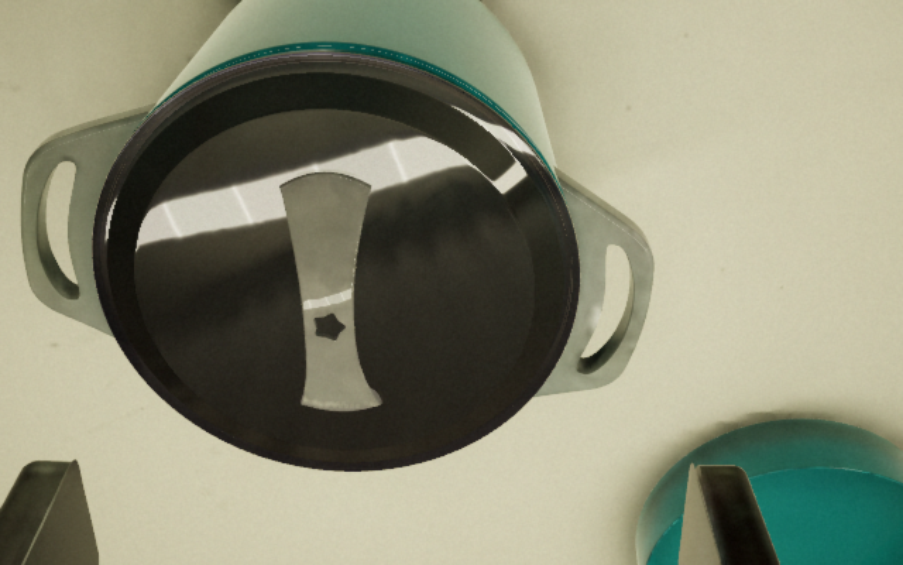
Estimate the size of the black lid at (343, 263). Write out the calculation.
Physical size ≈ 11.3 cm
Edges: (103, 183), (568, 339)
Apparent size = sqrt((568 - 103)^2 + (339 - 183)^2) = 490 px
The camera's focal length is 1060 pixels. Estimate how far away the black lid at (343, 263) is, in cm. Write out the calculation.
Depth = focal length * physical size / apparent size = 1060 * 11.3 / 490 = 24.4 cm
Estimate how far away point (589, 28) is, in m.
0.30
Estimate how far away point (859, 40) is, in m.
0.30
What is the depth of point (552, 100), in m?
0.32
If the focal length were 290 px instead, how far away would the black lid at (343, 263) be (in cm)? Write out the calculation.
Depth = focal length * physical size / apparent size = 290 * 11.3 / 490 = 6.7 cm
